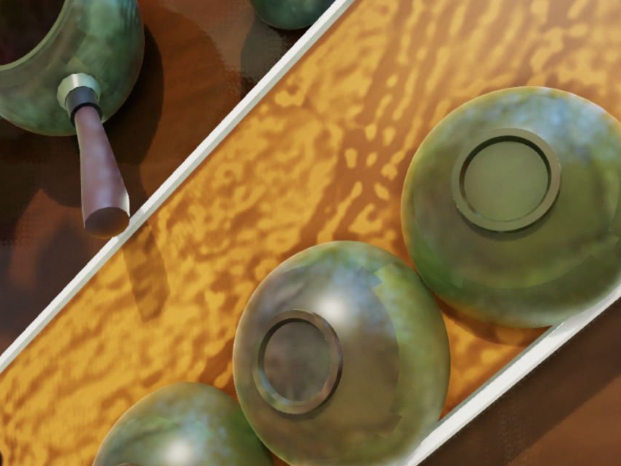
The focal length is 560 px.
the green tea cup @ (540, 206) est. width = 0.076 m.
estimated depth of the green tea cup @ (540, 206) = 0.154 m.
